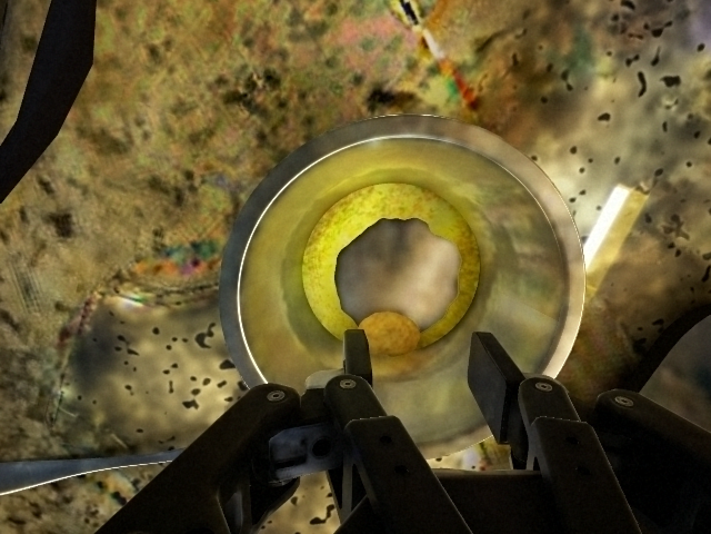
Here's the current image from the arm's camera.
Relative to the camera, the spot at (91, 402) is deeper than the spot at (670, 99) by 3.3 centimetres.
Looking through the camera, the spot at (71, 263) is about 21.6 centimetres away.
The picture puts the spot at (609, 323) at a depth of 23.2 centimetres.
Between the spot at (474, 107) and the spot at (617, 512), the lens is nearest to the spot at (617, 512).
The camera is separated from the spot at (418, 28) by 19.2 centimetres.
